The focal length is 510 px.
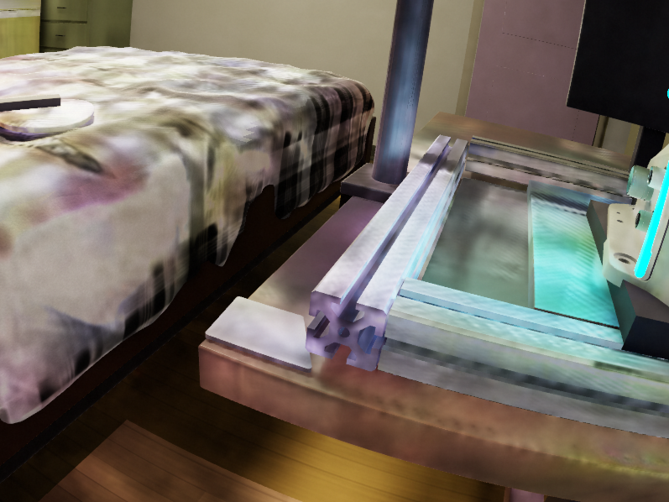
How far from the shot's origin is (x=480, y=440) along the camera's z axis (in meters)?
0.241

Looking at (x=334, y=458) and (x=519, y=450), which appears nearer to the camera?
(x=519, y=450)

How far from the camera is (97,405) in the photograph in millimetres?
1089

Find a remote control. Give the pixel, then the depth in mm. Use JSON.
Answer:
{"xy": [3, 102], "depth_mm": 799}

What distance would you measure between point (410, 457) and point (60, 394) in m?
0.661

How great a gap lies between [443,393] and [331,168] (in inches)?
56.66

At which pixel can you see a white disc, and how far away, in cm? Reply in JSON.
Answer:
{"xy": [70, 117], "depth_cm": 81.3}

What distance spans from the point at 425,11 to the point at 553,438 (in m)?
0.400

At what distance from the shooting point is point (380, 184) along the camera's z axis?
0.530 metres

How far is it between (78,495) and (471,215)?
915 millimetres

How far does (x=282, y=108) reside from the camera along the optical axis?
1.242 metres

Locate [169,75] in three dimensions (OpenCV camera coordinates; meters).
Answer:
(-0.539, -0.556, 1.507)

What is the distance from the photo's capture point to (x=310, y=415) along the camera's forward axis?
10.75 inches

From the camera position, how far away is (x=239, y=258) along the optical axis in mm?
1215

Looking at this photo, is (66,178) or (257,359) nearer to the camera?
(257,359)

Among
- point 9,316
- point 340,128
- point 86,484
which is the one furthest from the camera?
point 340,128

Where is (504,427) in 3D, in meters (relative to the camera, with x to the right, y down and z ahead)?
(0.089, 0.095, 0.248)

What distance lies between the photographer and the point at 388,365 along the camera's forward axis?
0.261m

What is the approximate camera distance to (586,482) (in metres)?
0.231
